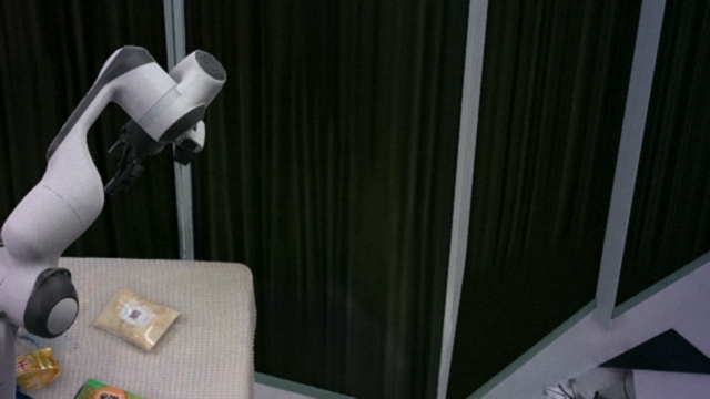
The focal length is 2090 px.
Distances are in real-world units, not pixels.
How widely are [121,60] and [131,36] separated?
772 millimetres

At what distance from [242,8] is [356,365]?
1.071 meters

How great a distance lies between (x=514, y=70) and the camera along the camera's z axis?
13.776 feet

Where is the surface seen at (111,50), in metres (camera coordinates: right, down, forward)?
(-0.505, -0.309, 4.341)

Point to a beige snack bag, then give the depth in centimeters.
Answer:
(142, 323), 422.6 centimeters

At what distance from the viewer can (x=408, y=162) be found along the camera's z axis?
14.262 feet

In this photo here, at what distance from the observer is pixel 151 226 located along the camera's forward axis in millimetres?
4726

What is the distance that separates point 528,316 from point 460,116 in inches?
35.43

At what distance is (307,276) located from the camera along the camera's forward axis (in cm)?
470.5

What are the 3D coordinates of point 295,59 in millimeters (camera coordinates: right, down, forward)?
(-120, -283, 4231)

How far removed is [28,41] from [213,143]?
452 mm

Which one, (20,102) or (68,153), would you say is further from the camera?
(20,102)

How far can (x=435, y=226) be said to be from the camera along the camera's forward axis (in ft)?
14.638

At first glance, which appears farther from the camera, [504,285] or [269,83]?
[504,285]

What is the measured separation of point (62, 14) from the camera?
4278mm

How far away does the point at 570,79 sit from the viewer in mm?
4425

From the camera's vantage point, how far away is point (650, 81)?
4.609 meters

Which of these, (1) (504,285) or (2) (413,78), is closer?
(2) (413,78)
